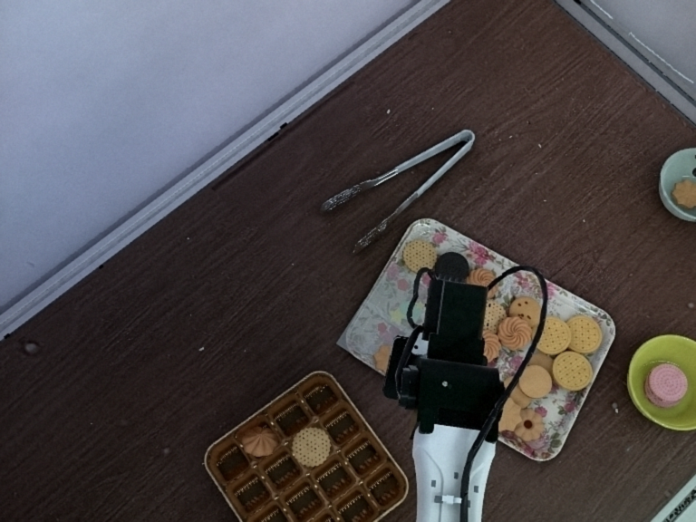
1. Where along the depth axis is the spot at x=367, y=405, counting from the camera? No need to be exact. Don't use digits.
Thirty-eight inches
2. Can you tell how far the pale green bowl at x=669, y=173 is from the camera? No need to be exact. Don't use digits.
Forty-one inches
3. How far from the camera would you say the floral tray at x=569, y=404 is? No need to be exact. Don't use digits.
Thirty-eight inches
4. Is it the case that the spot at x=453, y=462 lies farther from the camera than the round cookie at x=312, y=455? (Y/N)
N
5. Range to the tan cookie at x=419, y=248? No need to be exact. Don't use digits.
Forty inches
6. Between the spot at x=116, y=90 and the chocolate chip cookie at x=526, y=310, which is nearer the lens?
The spot at x=116, y=90
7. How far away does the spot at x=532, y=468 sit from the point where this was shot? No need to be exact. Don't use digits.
Thirty-seven inches
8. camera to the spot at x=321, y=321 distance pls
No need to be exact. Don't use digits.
Thirty-nine inches
